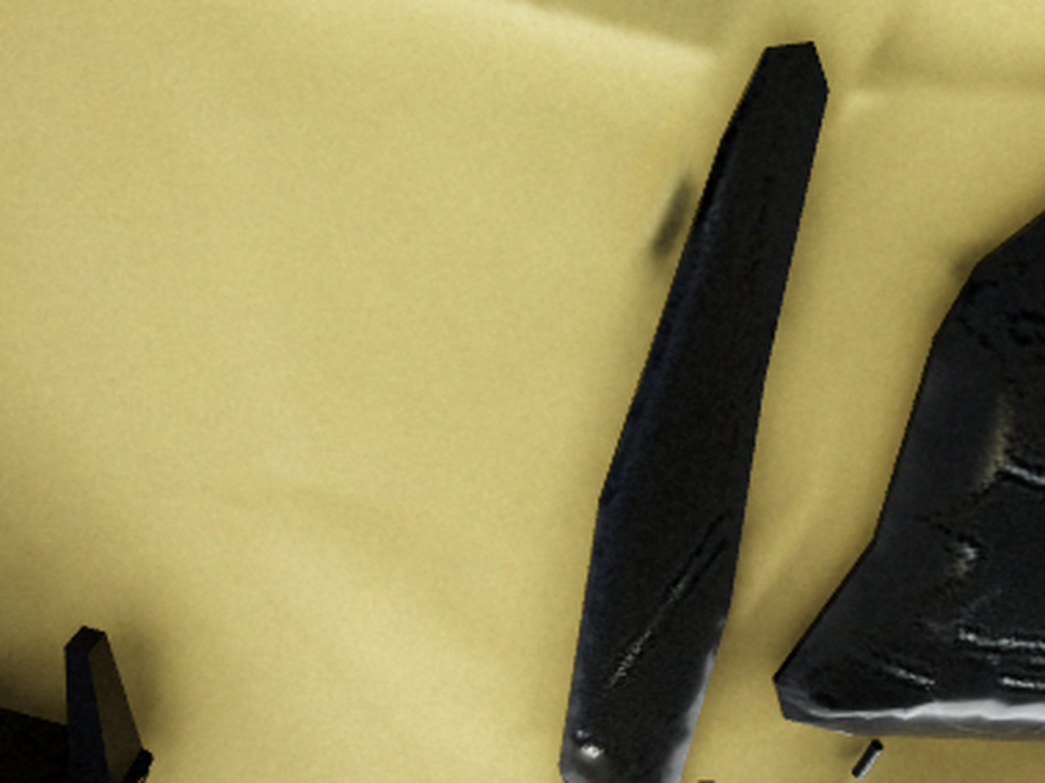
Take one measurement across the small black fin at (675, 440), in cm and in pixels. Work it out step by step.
Real size ≈ 2.5 cm
Edge pixels: (620, 430), (752, 456)
Apparent size = √((752 - 620)² + (456 - 430)²) = 135 px
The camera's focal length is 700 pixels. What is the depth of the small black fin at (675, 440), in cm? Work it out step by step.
Depth = focal length × real size / apparent size = 700 × 2.5 / 135 = 13.0 cm
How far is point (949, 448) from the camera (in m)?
0.12
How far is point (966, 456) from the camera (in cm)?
12.4
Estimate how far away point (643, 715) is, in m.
0.15
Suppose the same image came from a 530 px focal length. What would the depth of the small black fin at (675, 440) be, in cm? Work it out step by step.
Depth = focal length × real size / apparent size = 530 × 2.5 / 135 = 9.8 cm
